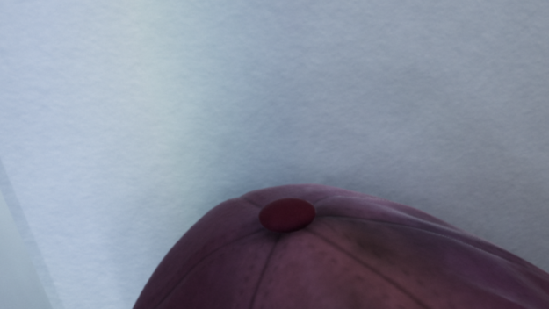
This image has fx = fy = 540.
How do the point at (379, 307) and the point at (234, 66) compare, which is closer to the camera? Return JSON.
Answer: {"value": "point at (379, 307)"}
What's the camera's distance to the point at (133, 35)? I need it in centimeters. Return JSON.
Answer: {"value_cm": 19}
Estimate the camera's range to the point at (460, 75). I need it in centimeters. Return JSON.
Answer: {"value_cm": 21}
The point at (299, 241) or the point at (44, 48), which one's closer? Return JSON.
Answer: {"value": "point at (299, 241)"}
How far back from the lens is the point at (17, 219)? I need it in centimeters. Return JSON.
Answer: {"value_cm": 22}
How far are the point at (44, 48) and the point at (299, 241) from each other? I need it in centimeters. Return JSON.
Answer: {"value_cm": 12}
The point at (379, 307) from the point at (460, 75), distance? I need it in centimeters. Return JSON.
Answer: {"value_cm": 14}
